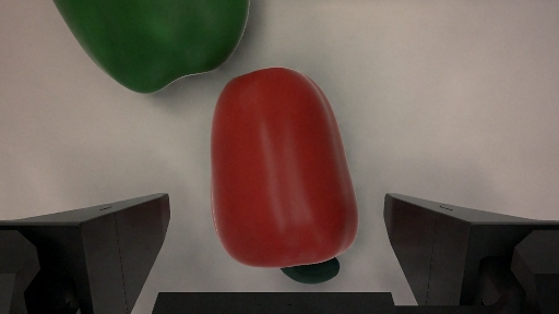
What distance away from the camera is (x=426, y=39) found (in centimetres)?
23.7

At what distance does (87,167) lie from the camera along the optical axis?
0.876ft

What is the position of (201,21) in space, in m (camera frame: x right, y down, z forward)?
(-0.029, -0.050, 0.203)

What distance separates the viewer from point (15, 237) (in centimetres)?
13.1

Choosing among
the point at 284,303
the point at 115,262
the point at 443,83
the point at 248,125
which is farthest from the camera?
the point at 443,83

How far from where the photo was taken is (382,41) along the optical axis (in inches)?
9.44

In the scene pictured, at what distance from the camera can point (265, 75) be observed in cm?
20.3

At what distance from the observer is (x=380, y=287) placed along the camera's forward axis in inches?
10.23

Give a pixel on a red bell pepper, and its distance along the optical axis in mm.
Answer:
[270, 149], 195 mm

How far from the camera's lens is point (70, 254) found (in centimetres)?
14.1

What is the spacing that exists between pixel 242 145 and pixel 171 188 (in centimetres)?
7.8

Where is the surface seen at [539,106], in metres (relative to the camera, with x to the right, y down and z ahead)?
(0.111, -0.022, 0.237)

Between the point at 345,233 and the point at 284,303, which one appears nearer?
the point at 284,303

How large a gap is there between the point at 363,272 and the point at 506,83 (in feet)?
0.35

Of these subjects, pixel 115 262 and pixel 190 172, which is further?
pixel 190 172

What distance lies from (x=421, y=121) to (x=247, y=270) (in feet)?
0.35

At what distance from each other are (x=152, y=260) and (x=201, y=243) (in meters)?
0.08

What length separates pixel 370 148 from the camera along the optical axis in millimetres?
249
